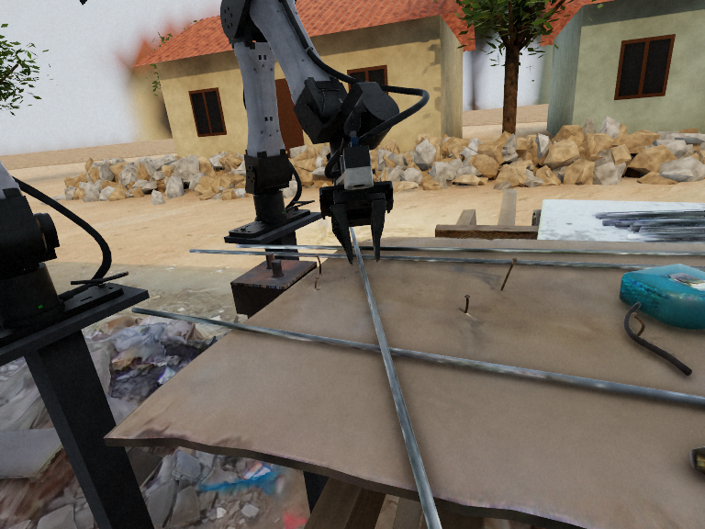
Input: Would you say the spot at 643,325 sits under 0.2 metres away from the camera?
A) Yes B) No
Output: B
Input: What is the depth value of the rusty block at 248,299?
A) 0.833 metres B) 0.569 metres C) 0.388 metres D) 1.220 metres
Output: B
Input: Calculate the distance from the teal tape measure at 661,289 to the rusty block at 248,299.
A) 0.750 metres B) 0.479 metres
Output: B
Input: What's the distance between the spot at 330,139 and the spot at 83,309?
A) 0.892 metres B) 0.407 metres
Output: B
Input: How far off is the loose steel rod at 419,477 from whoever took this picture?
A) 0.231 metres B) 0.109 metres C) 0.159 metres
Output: A
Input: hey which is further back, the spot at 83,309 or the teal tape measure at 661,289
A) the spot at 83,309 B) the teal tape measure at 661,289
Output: A
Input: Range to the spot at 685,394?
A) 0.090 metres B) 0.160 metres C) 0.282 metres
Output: C
